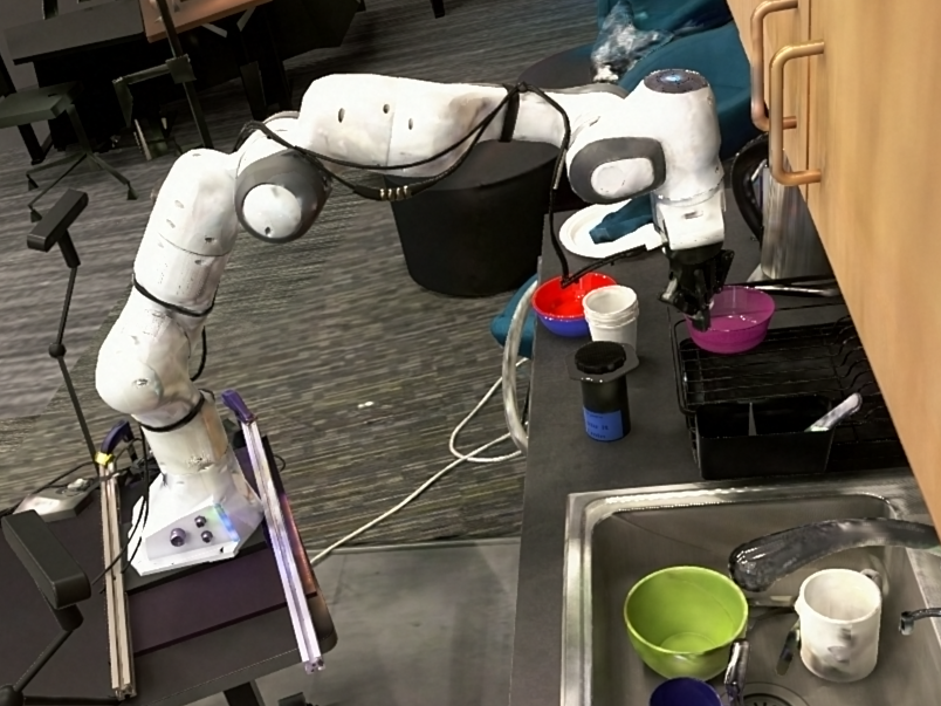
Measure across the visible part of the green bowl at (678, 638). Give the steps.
Real size: about 13.7 cm
Edges: (626, 624), (746, 624)
Size in the image = 746 - 626 = 120 px
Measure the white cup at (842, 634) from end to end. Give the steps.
Real size: about 13.3 cm
Edges: (842, 569), (842, 682)
Size in the image = 682 - 569 = 113 px
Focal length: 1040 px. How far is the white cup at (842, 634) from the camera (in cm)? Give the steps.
Depth = focal length * real size / size in the image = 1040 * 13.3 / 113 = 122.4 cm
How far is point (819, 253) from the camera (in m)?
1.614
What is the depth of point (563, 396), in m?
1.600
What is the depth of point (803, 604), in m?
1.212
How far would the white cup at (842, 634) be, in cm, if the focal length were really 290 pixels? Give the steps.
Depth = focal length * real size / size in the image = 290 * 13.3 / 113 = 34.1 cm
